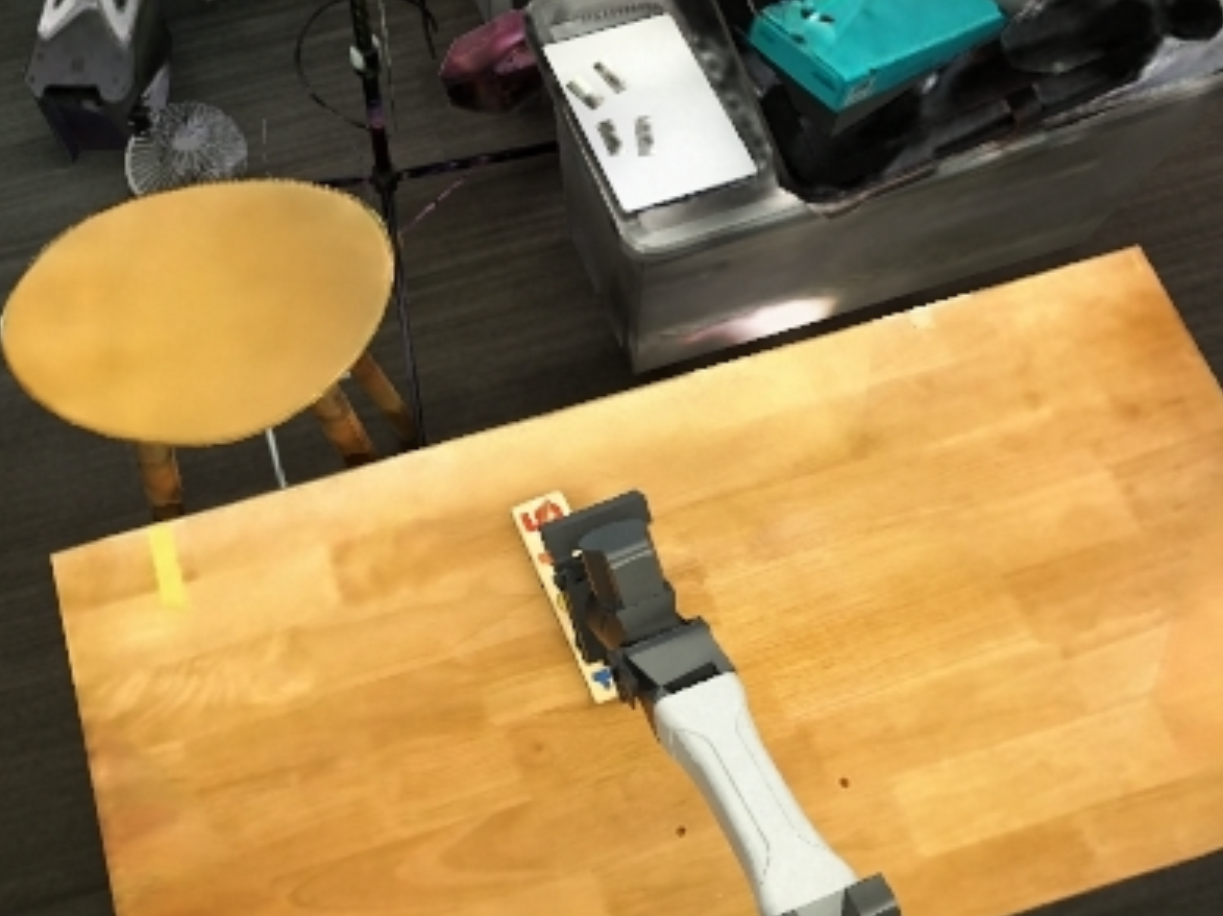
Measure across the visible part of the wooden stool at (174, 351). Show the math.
Physical size ~ 38.4 cm
Opposite edges: (28, 392), (390, 291)
Apparent size = sqrt((390 - 28)**2 + (392 - 291)**2) = 376 px
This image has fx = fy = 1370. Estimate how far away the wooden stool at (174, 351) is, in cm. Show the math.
Distance from the camera = focal length * physical size / apparent size = 1370 * 38.4 / 376 = 139.9 cm
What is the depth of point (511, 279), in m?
2.391
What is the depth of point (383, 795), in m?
1.279
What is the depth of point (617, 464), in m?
1.398
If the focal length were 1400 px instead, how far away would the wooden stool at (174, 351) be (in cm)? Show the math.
Distance from the camera = focal length * physical size / apparent size = 1400 * 38.4 / 376 = 143.0 cm
